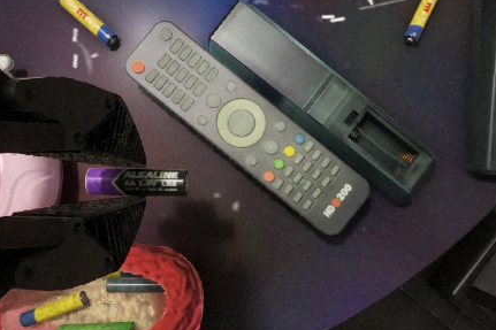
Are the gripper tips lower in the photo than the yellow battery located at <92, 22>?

yes

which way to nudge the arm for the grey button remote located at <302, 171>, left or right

right

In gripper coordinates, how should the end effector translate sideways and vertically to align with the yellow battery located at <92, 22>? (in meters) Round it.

left by 0.06 m, up by 0.11 m

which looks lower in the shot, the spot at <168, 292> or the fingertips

the spot at <168, 292>

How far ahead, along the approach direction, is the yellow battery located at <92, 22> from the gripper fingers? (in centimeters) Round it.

5 cm

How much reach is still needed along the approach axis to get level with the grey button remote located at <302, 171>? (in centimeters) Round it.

7 cm

